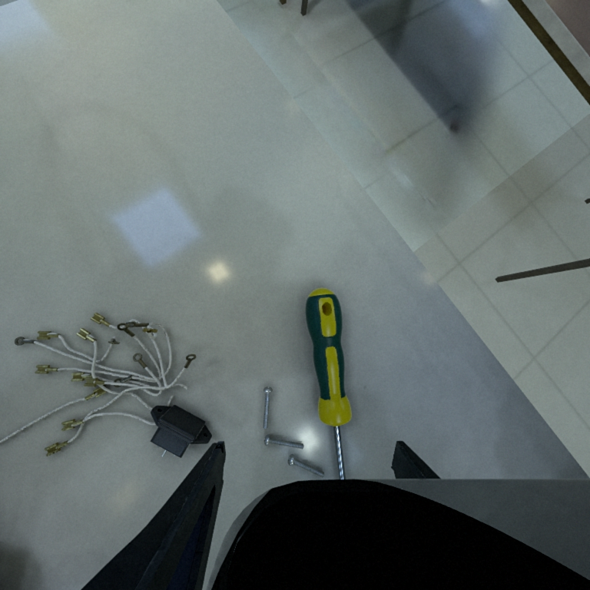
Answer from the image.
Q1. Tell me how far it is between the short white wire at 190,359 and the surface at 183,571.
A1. roughly 10.2 cm

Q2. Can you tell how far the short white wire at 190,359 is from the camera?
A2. It's 15.4 cm away.

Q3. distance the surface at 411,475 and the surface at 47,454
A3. Just about 24.7 cm.

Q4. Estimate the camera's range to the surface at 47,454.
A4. It's about 15.7 cm away.

